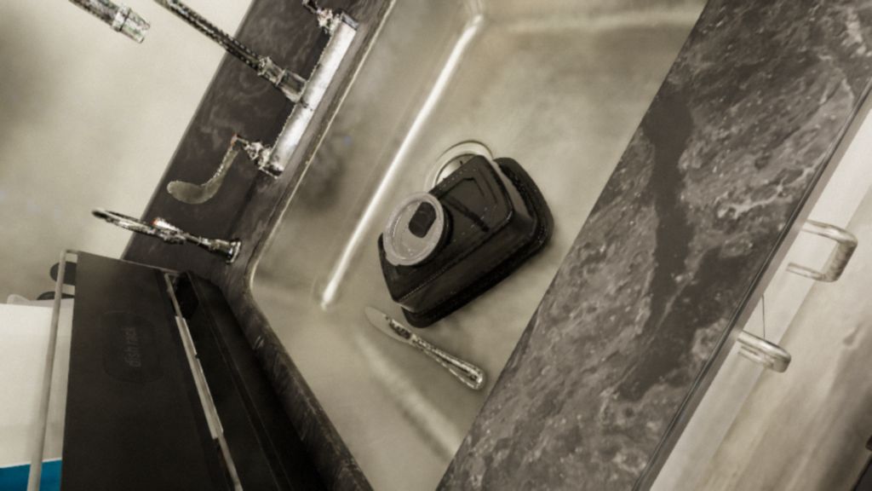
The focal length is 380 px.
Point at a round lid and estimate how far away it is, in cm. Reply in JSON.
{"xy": [410, 230], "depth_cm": 45.2}
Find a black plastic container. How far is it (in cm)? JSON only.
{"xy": [479, 258], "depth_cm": 40.9}
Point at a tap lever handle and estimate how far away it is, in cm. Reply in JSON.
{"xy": [174, 187], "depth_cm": 46.3}
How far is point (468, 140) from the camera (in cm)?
53.3
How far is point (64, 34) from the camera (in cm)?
42.5
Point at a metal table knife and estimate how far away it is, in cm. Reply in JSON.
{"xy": [468, 374], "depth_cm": 39.8}
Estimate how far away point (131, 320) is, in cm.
36.0
